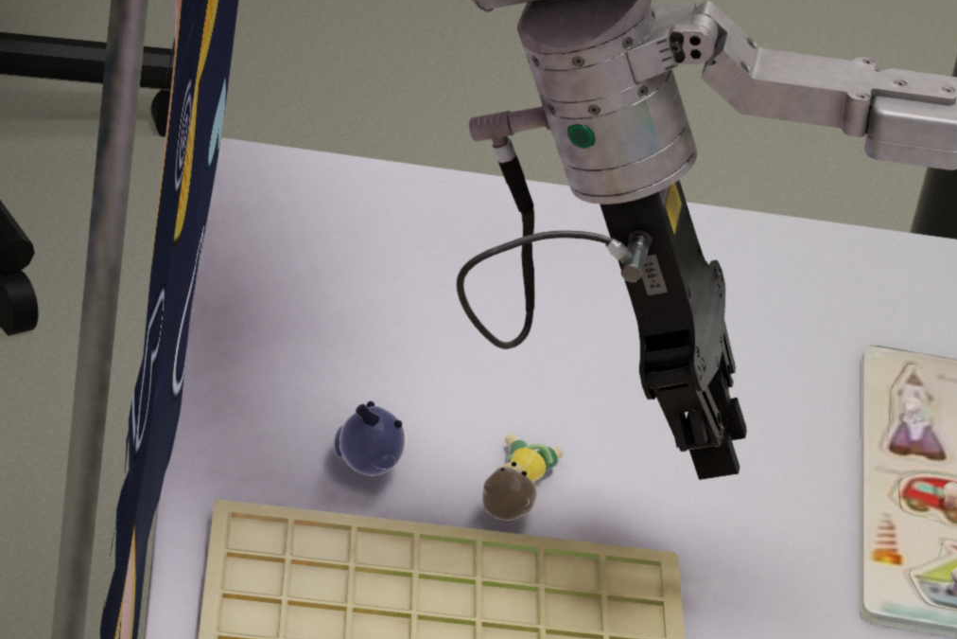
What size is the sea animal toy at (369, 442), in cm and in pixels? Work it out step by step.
True span ≈ 3.2 cm
Edges: (349, 466), (394, 415)
Span in the image = sqrt((394 - 349)^2 + (466 - 415)^2) = 68 px
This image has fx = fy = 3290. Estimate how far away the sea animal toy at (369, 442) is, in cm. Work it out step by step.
Distance = focal length * true span / span in the image = 3290 * 3.2 / 68 = 154.8 cm
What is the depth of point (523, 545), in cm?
152.3
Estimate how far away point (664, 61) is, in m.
1.356
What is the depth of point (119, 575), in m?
1.299
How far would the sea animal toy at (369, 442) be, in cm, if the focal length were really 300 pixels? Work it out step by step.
Distance = focal length * true span / span in the image = 300 * 3.2 / 68 = 14.1 cm
